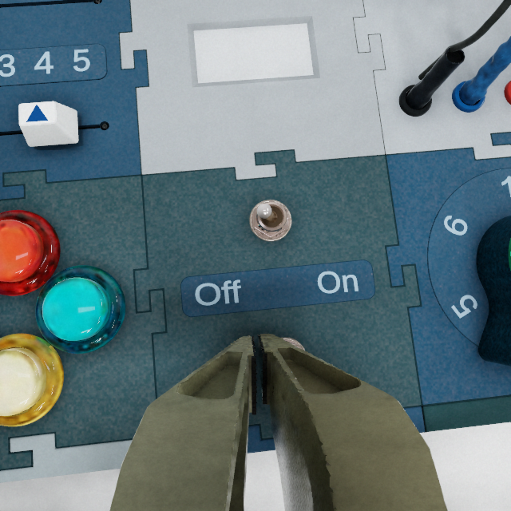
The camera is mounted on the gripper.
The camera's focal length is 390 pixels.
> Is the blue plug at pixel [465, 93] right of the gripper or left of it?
Right.
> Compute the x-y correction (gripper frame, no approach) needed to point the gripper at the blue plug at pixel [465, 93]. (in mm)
Right: 87 mm, up: 88 mm.
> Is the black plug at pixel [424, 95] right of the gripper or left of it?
Right.
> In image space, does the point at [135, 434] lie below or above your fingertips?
Below.
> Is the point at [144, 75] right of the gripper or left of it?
Left.
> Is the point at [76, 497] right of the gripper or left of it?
Left.
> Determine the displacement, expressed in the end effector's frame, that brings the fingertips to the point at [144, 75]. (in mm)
Left: 45 mm, up: 95 mm, forward: 59 mm.
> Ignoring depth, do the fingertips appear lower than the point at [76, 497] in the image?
No.
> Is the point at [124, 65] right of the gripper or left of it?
Left.
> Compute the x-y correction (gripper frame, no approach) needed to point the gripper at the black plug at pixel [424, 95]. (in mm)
Right: 68 mm, up: 87 mm.
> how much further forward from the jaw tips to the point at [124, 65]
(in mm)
61 mm.
